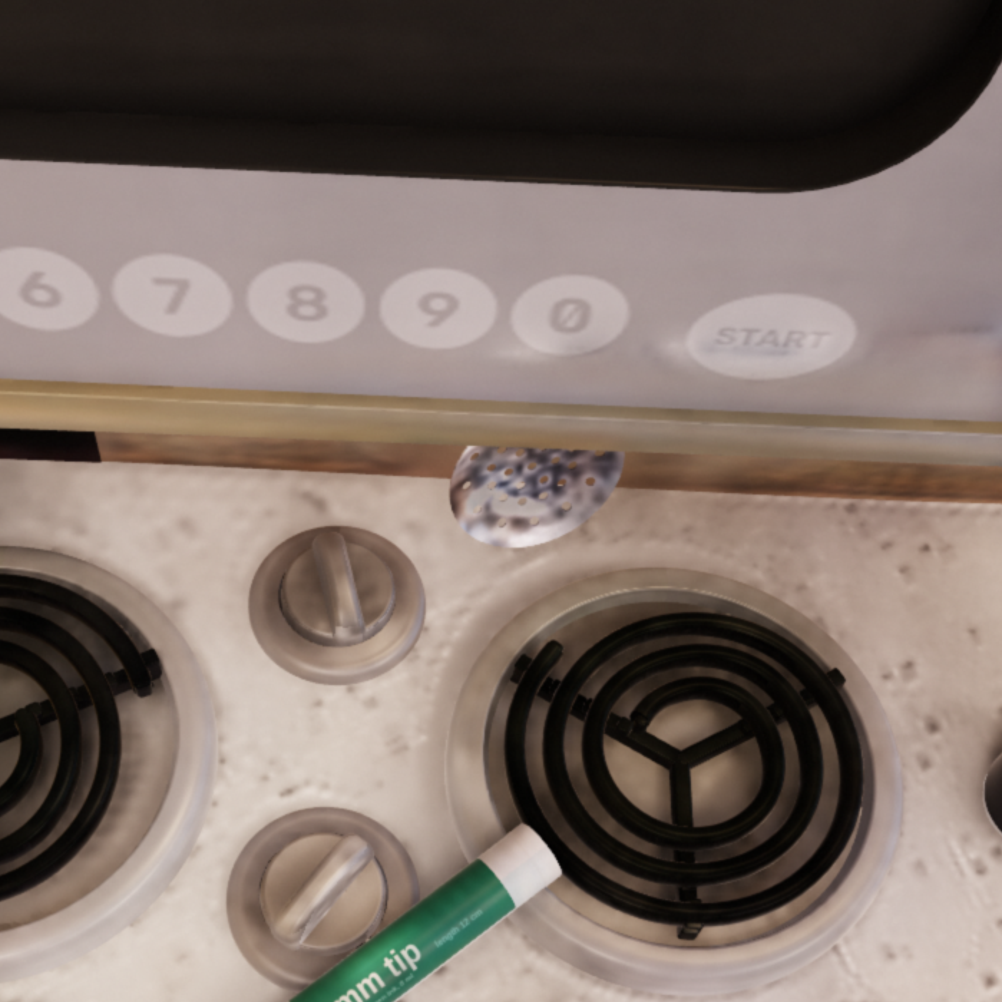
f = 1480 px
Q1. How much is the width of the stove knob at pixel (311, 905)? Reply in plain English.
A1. For the stove knob at pixel (311, 905), the width is 34 millimeters.

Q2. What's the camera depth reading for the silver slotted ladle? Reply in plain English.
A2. The silver slotted ladle has a depth from the camera of 413 millimeters.

